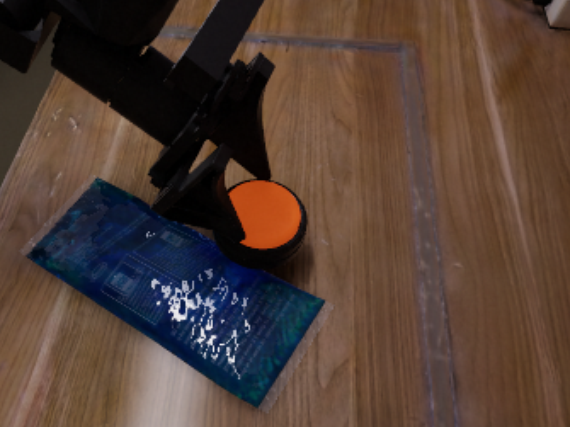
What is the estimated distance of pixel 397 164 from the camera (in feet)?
1.974

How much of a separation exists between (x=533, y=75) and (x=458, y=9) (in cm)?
15.6

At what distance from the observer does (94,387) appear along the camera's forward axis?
430mm

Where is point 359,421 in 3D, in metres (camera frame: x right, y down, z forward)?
(0.060, 0.176, 0.433)

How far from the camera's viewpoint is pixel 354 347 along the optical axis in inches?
18.50

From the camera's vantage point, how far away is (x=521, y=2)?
79.6cm

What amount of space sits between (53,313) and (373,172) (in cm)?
36.9

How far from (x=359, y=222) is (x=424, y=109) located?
0.194 meters

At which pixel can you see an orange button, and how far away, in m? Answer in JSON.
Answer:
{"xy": [257, 211], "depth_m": 0.469}

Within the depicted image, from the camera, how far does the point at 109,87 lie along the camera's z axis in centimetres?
36.5

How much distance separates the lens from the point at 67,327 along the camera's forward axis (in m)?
0.460

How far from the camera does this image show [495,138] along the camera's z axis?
63.4 cm

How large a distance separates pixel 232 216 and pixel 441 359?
22.9cm

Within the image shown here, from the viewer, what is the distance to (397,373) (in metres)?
0.459

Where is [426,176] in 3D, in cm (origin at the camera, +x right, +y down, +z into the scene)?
(15.3, -4.0, 59.4)
